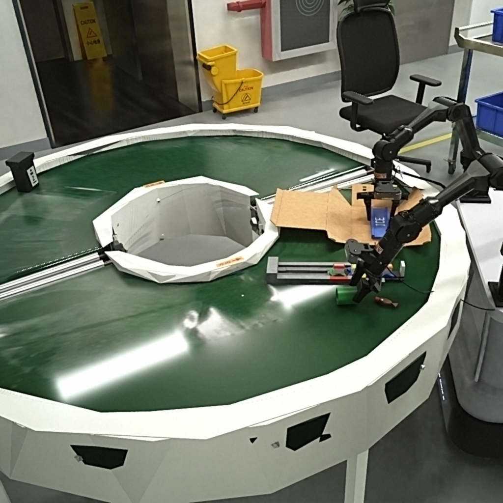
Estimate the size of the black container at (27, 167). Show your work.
Real size: about 15.1 cm
Opposite edges: (17, 153), (33, 189)
Size in the image = sqrt((33 - 17)^2 + (189 - 153)^2) = 39 px
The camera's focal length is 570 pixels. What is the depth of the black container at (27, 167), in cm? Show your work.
Distance = focal length * real size / size in the image = 570 * 15.1 / 39 = 220.7 cm
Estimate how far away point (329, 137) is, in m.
2.48
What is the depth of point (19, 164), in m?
2.17
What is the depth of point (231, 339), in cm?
147.1
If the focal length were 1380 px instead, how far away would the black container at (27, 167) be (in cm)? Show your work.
Distance = focal length * real size / size in the image = 1380 * 15.1 / 39 = 534.3 cm
